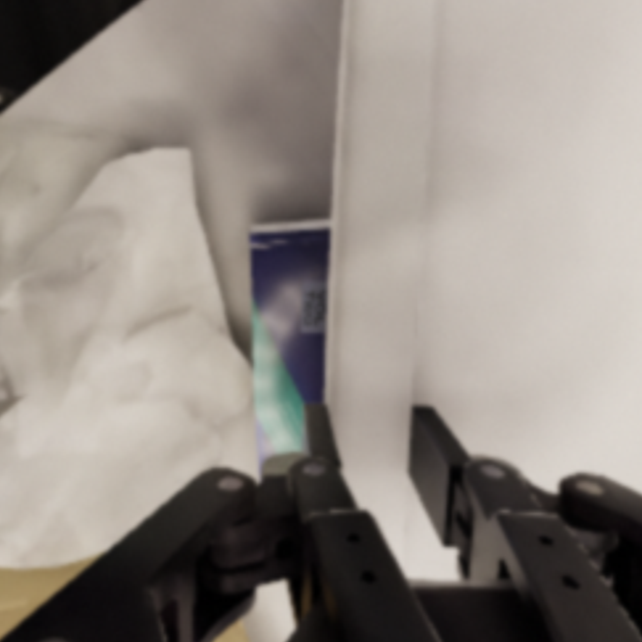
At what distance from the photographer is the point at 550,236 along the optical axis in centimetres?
16.3

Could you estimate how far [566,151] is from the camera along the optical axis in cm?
15.7

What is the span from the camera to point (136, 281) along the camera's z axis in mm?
286

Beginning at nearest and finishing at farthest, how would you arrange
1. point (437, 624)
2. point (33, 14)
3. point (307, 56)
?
point (437, 624) → point (307, 56) → point (33, 14)

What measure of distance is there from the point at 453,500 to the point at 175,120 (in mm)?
235

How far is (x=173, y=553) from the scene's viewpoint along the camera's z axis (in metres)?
0.093

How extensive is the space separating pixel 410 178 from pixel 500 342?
0.188ft

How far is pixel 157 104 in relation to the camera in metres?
0.273

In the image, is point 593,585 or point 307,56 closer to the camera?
point 593,585

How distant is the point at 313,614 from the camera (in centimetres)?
9.0

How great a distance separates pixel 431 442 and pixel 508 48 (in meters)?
0.110

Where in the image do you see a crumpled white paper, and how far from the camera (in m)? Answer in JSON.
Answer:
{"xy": [101, 294], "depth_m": 0.288}

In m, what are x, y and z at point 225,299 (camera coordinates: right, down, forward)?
(-0.057, -0.015, 0.305)

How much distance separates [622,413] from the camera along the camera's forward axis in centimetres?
17.9

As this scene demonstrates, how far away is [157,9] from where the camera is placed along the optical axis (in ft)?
0.856

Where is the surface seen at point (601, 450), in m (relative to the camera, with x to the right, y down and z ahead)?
(0.085, 0.037, 0.182)

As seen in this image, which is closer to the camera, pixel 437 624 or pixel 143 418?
pixel 437 624

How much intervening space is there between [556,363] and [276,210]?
17.3cm
